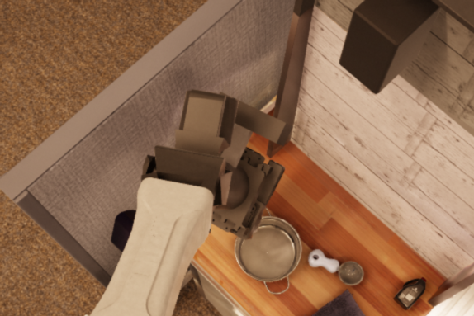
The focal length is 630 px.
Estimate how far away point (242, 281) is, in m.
0.90
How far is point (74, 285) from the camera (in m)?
1.41
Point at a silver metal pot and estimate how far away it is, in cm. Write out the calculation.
Position in the image: (270, 246)
Opposite edges: (250, 277), (292, 225)
Span in pixels = sqrt((292 - 250)^2 + (277 - 225)^2) = 67 px
Physical span ≈ 9.5 cm
Distance = focal length * physical span / span in pixels = 630 * 9.5 / 67 = 89.3 cm
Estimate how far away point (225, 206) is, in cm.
71.4
